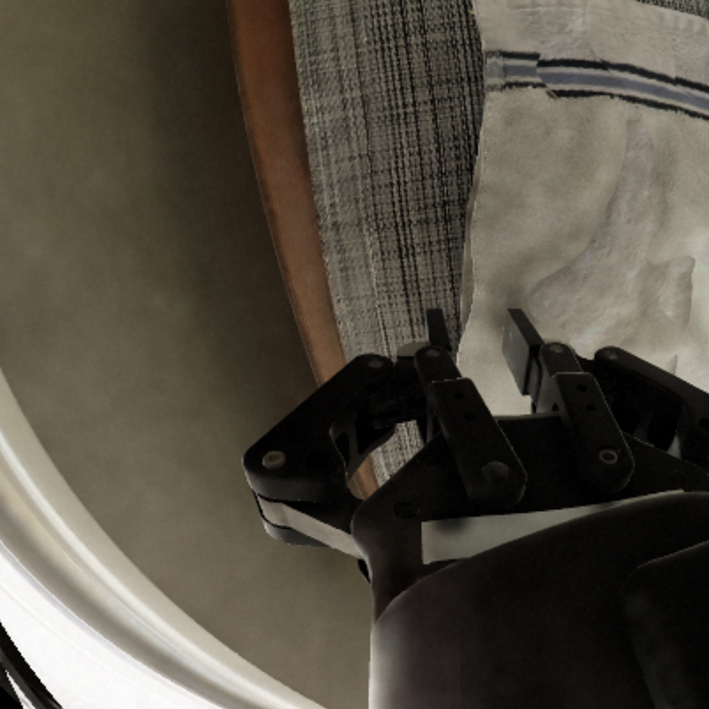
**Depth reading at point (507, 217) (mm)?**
Looks like 148 millimeters.

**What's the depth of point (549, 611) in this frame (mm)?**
That's 33 millimeters.

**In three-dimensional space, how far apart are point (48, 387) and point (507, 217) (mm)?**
Looks like 204 millimeters.

